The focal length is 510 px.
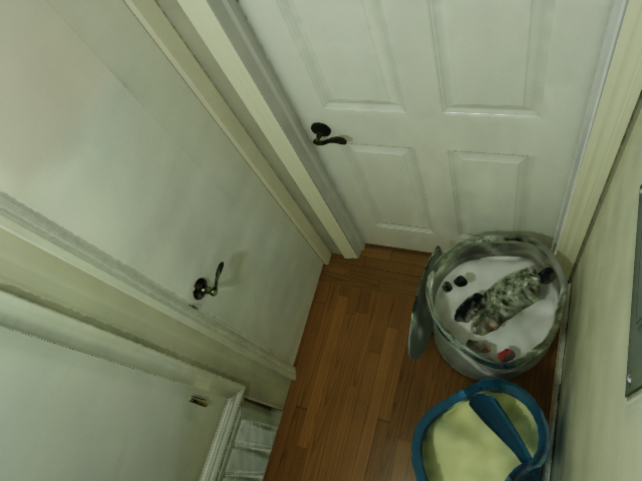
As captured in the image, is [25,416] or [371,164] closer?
[25,416]

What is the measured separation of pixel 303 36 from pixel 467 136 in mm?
536

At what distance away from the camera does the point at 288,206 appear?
194.2 cm

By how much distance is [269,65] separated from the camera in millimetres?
1374

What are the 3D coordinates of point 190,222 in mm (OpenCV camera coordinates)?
(-367, -49, 1428)

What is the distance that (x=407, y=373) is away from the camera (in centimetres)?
211.8

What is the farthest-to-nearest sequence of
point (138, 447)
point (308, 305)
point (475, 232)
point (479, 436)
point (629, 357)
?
point (308, 305) > point (475, 232) > point (479, 436) > point (138, 447) > point (629, 357)

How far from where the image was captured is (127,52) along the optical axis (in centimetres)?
113.3

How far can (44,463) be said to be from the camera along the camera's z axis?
107.5cm

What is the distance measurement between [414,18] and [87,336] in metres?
0.993

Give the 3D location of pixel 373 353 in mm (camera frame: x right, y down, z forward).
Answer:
(227, 486, 2194)

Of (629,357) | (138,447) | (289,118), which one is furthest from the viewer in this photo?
(289,118)

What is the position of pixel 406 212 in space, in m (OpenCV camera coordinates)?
(0.336, -0.108, 1.995)

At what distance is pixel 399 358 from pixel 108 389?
126.4 cm

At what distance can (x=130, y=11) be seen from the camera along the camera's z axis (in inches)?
44.29

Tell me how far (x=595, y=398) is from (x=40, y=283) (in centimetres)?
116.5

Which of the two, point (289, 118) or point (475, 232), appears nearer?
point (289, 118)

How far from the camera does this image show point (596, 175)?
4.233ft

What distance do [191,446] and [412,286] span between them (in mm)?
1148

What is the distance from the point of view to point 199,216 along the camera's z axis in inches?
57.59

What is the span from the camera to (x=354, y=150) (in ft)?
5.521

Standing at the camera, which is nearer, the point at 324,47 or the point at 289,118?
the point at 324,47

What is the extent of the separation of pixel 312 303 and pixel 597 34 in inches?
64.52
